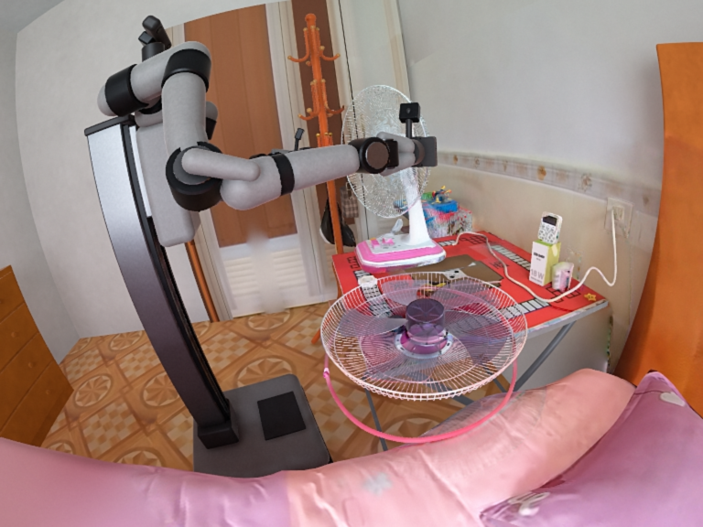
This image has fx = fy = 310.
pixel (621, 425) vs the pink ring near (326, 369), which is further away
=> the pink ring near (326, 369)
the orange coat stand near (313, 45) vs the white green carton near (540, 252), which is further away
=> the orange coat stand
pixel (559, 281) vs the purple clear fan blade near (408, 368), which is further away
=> pixel (559, 281)
